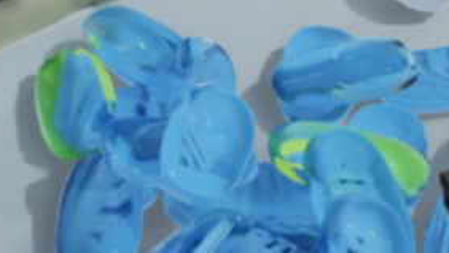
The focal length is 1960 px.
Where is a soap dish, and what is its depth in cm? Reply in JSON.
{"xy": [70, 128], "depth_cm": 138.7}
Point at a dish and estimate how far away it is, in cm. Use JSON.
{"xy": [298, 80], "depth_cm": 143.3}
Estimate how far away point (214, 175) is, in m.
1.338
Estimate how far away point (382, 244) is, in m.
1.268
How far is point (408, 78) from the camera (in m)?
1.455
